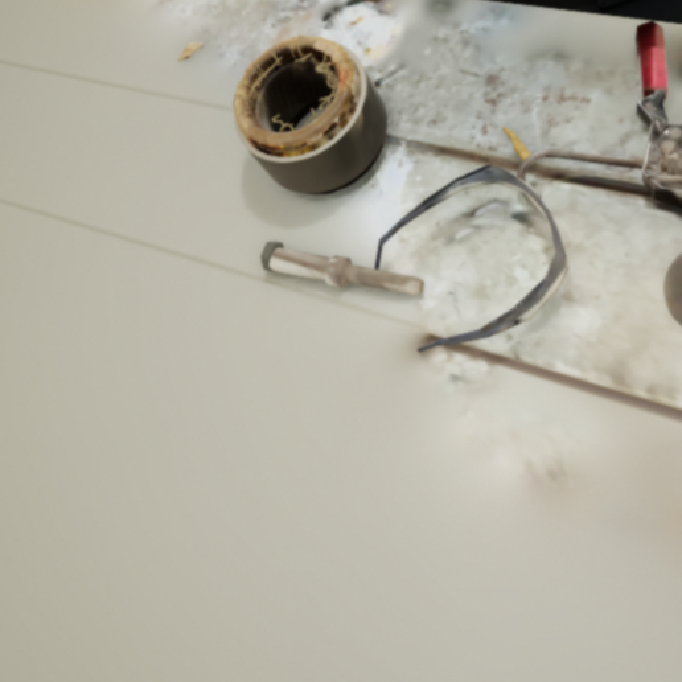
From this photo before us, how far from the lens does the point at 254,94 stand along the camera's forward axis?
94.5 cm

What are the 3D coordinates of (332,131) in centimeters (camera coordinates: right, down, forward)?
(-0.8, -19.8, 89.5)

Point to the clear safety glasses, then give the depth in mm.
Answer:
(498, 184), 880 mm

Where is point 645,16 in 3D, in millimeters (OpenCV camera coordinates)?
(511, -544, 1565)

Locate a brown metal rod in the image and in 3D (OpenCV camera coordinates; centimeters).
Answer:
(319, 268), at (-2.1, -7.0, 92.5)

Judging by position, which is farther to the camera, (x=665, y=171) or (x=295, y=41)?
(x=295, y=41)

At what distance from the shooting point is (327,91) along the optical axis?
988mm

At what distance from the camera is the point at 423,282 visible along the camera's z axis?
89.4cm

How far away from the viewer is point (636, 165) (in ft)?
2.73

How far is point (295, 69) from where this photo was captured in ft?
3.13

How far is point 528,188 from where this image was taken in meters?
0.85

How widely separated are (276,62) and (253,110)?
53 mm

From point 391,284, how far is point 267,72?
0.25 meters

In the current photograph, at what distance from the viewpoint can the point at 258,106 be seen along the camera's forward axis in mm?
945

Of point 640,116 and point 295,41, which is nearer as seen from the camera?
point 640,116

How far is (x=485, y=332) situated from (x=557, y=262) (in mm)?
86

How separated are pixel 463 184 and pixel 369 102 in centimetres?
12.6

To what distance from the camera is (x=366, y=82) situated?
907 millimetres

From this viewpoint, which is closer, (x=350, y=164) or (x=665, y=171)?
(x=665, y=171)
